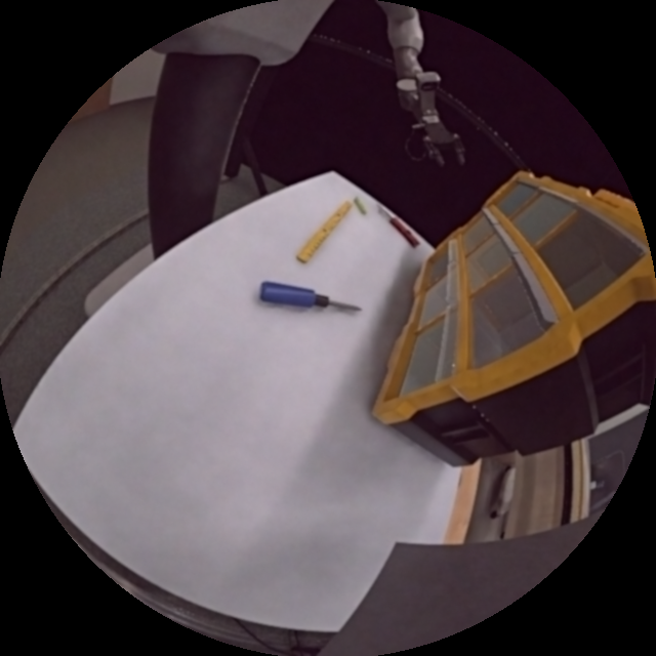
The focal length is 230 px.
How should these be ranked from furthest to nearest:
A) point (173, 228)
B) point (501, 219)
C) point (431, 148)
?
point (431, 148)
point (173, 228)
point (501, 219)

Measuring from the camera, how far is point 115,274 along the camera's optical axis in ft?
1.551

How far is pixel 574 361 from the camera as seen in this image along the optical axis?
80 millimetres

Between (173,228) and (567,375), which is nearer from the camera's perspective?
(567,375)

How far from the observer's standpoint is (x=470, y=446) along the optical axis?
0.198m

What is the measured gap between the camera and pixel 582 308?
72 mm

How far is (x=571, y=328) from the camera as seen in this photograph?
0.076m

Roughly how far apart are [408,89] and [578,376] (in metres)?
0.664

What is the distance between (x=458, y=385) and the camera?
0.473 feet

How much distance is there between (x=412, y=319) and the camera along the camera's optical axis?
32.6cm

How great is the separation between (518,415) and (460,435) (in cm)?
7.8

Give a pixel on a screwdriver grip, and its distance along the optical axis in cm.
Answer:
[271, 292], 22.9 cm

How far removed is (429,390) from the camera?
0.172m

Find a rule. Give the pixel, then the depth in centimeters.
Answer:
[314,245], 31.4 centimeters

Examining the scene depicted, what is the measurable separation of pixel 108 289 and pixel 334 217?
0.670 m

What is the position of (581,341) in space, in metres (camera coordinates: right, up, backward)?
(0.158, -0.009, -0.078)

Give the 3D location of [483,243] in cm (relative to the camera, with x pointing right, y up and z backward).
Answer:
(23.5, 12.8, -27.4)

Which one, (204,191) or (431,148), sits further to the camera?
(431,148)

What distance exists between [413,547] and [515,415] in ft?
0.410
